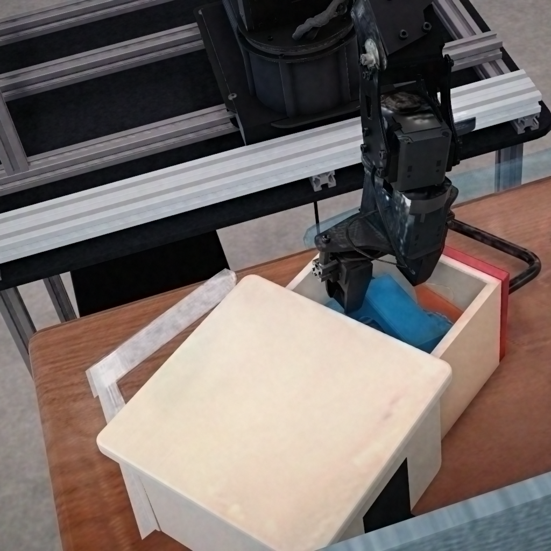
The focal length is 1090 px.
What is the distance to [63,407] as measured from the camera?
0.773m

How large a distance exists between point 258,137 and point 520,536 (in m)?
0.586

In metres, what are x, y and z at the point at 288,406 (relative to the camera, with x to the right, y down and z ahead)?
(0.008, 0.075, 0.622)

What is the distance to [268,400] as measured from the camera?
2.056 feet

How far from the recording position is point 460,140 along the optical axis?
587mm

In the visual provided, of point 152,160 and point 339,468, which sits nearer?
point 339,468

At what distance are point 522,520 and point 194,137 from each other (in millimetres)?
641

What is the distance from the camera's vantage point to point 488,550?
14.92 inches

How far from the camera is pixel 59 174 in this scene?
947 mm

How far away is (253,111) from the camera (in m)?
0.921

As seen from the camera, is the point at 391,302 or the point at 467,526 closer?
the point at 467,526

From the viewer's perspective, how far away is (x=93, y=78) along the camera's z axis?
107.9 centimetres

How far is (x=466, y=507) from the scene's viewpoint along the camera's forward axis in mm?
365

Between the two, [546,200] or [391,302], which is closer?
[391,302]

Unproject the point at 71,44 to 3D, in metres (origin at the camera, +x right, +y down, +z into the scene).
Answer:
(-0.210, -0.238, 1.125)

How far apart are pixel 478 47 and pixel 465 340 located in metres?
0.388

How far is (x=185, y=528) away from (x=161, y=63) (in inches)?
21.98
